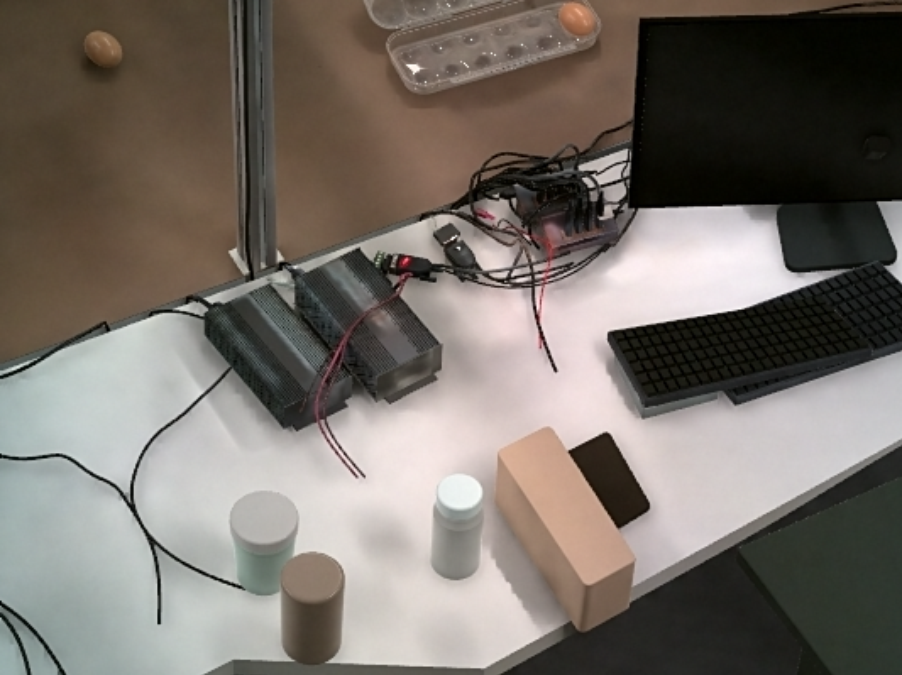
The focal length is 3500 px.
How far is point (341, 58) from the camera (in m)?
4.813
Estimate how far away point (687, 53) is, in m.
4.275
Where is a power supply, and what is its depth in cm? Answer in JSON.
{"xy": [388, 366], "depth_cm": 438.4}
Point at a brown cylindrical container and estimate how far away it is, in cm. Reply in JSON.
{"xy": [305, 611], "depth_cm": 405.4}
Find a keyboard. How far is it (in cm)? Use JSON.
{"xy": [667, 351], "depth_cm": 444.9}
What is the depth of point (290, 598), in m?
4.048
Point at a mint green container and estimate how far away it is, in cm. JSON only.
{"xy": [266, 525], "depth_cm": 412.9}
